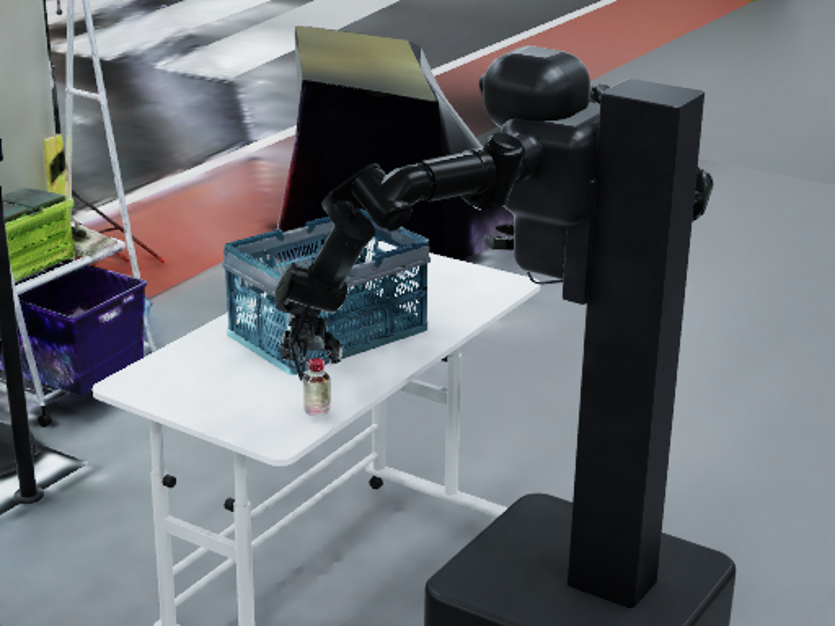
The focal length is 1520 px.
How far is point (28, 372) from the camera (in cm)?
514.6
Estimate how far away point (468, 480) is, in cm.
476.2
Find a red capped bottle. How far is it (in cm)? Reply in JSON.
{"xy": [312, 408], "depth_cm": 348.9}
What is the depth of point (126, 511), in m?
4.588
